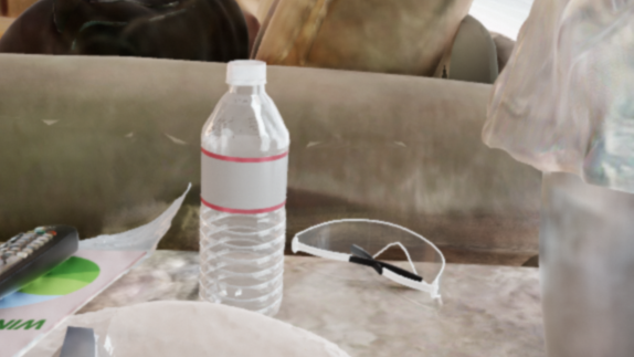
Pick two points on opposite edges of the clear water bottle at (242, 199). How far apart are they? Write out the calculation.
Real span: about 6.2 cm
Edges: (201, 199), (285, 200)
Apparent span = sqrt((285 - 201)^2 + (200 - 199)^2) = 84 px
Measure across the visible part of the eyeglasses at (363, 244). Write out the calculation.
Real span: about 12.5 cm
Edges: (310, 227), (442, 270)
Apparent span = sqrt((442 - 310)^2 + (270 - 227)^2) = 139 px
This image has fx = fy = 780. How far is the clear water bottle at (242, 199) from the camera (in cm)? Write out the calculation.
Distance from the camera = focal length * real span / apparent span = 780 * 6.2 / 84 = 57.6 cm
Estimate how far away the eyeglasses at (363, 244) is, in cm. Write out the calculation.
Distance from the camera = focal length * real span / apparent span = 780 * 12.5 / 139 = 70.1 cm
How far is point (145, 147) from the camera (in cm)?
71.0
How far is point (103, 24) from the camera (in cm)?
94.2
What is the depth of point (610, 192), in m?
0.431
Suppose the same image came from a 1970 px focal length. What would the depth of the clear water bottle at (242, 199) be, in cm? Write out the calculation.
Distance from the camera = focal length * real span / apparent span = 1970 * 6.2 / 84 = 145.4 cm
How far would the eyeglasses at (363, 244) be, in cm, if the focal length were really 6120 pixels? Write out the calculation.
Distance from the camera = focal length * real span / apparent span = 6120 * 12.5 / 139 = 550.4 cm
